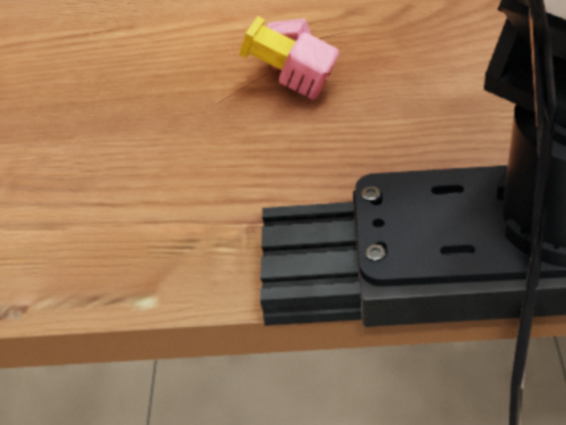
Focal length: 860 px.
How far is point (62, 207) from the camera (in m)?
0.48
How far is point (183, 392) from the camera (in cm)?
127.1
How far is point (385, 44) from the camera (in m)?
0.56
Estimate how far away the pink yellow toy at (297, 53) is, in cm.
51.8
